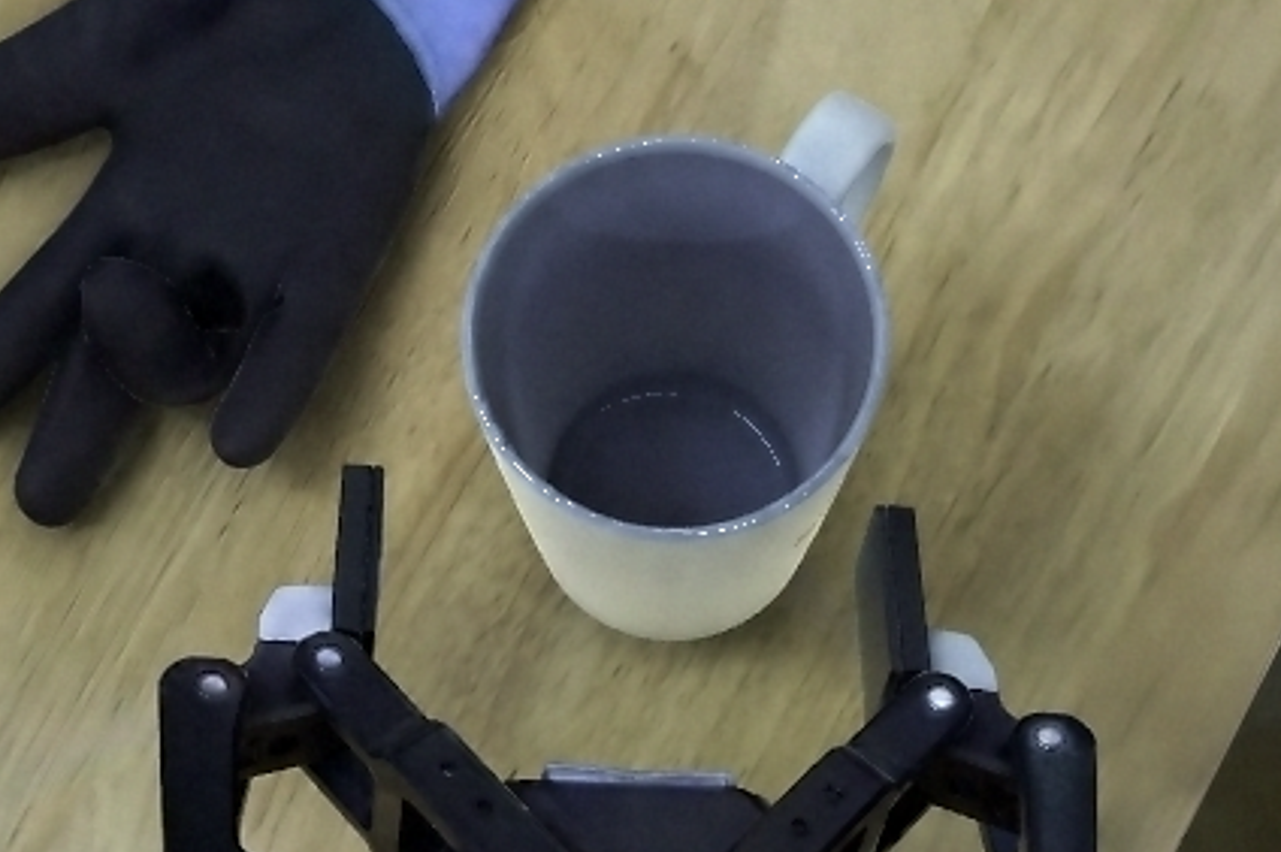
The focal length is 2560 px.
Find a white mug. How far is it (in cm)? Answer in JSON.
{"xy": [657, 318], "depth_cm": 59.3}
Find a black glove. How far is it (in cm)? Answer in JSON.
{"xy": [342, 25], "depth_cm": 63.7}
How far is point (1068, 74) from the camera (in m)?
0.65
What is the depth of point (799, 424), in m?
0.60
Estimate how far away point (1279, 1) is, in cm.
65.6
